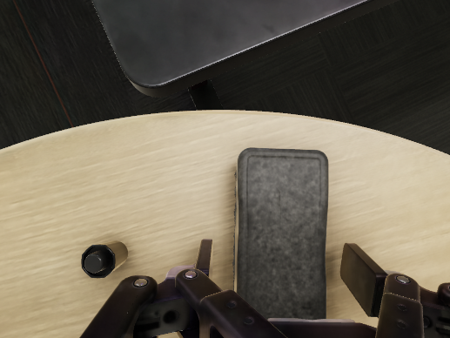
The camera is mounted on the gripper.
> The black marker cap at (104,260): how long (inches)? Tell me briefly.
Lengthwise, the black marker cap at (104,260) comes in at around 1.0 in.
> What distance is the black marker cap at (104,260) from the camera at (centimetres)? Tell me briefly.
The camera is separated from the black marker cap at (104,260) by 14.6 cm.
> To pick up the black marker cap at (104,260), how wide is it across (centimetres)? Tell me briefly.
The estimated width of the black marker cap at (104,260) is 1.7 cm.
